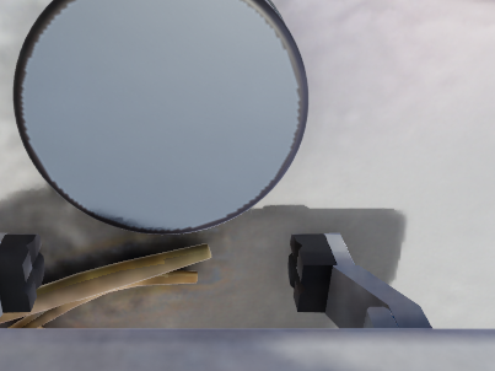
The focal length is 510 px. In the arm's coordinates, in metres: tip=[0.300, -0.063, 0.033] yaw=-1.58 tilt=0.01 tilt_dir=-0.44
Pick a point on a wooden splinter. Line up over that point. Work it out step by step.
Wooden splinter: at (57, 299)
Spot straight below the gripper: (168, 211)
Gap right in the image: about -0.041 m
Gap up in the image: about -0.031 m
Image right, in the arm's axes = (cos(yaw), sin(yaw)) = (cos(-1.58), sin(-1.58)) = (-0.009, -1.000)
Image up, in the arm's axes = (-sin(yaw), cos(yaw)) = (1.000, -0.009)
Move = gap right * image right + gap up * image up = -0.041 * (-0.009, -1.000) + (-0.031) * (1.000, -0.009) = (-0.031, 0.041) m
Goal = tip + move = (0.300, -0.063) + (-0.031, 0.041) = (0.269, -0.022) m
Length of the move = sqrt((-0.031)^2 + 0.041^2) = 0.051 m
Lined up before the move (within 0.02 m)? 0.051 >= 0.02, so no
